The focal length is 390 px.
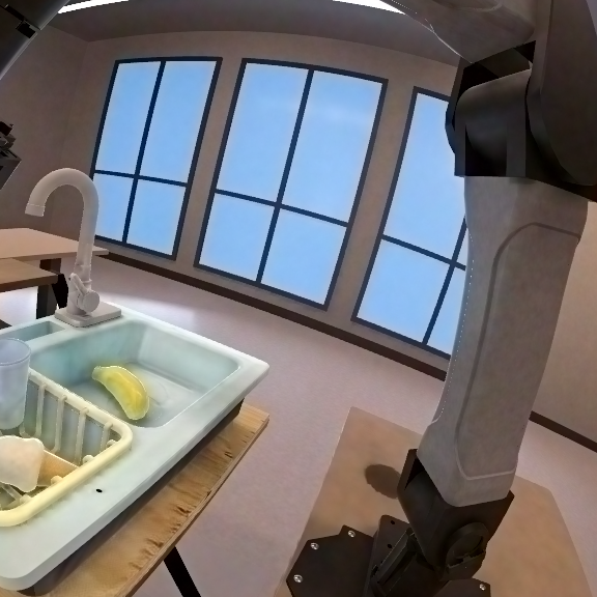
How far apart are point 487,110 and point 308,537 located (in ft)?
1.30

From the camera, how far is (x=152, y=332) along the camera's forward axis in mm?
486

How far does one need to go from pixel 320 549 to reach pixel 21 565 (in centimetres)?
29.4

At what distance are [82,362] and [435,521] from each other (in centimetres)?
39.3

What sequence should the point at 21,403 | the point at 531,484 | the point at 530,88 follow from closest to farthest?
the point at 530,88
the point at 21,403
the point at 531,484

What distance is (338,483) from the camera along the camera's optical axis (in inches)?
18.11

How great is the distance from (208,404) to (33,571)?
222 mm

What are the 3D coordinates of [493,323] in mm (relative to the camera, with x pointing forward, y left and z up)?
(199, -109, -10)

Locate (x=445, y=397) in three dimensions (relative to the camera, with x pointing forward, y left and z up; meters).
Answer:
(0.242, -0.099, -0.061)

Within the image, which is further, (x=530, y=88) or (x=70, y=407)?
(x=70, y=407)

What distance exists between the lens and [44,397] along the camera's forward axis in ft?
0.88

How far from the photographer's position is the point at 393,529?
361 mm

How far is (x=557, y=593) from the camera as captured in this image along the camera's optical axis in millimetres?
340

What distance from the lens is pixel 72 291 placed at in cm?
41.1

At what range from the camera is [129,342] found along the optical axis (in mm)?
476

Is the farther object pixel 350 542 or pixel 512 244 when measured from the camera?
pixel 350 542

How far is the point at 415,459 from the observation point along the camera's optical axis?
26.2 cm
